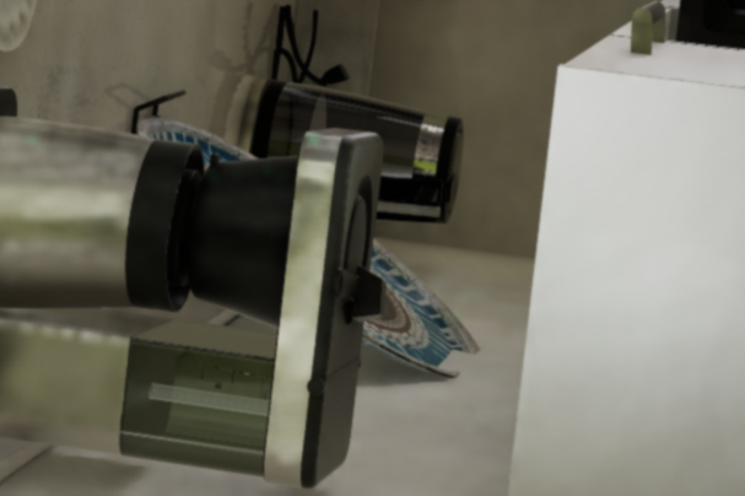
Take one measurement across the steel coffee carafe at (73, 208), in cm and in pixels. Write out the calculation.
Real size ≈ 14.1 cm
Endpoints: (61, 308), (84, 125)
Size in pixels = √((84 − 61)² + (308 − 125)²) = 184 px
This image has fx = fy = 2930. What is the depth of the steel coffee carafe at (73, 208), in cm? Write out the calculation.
Distance = focal length × real size ÷ size in pixels = 2930 × 14.1 ÷ 184 = 224.5 cm
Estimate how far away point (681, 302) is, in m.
1.998
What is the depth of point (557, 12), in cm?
372.8
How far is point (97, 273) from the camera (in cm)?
221.4
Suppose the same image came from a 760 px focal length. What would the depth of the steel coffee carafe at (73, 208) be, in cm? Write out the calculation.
Distance = focal length × real size ÷ size in pixels = 760 × 14.1 ÷ 184 = 58.2 cm
